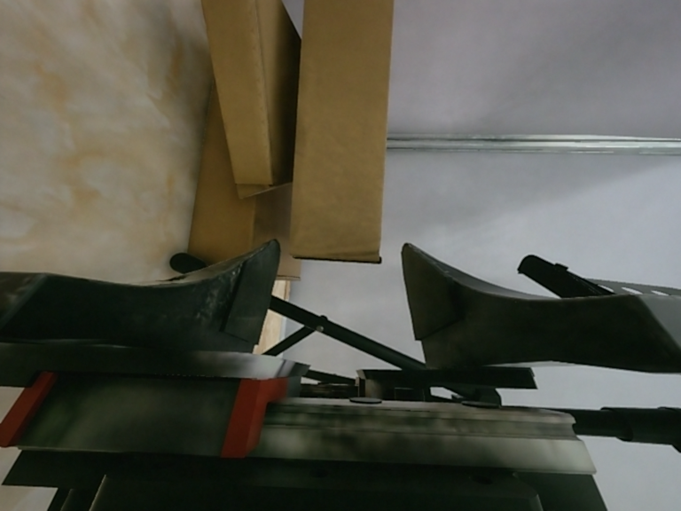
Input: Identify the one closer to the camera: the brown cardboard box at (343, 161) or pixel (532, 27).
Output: The brown cardboard box at (343, 161).
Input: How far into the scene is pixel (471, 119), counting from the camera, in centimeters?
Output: It's 45.8 centimeters away.
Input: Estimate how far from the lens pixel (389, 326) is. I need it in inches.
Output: The depth is 18.6 inches.
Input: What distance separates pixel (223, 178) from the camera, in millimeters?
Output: 199 millimeters or so.
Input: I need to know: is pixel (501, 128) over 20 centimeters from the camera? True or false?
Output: True.
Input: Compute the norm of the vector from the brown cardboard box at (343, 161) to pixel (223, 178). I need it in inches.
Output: It's about 5.2 inches.
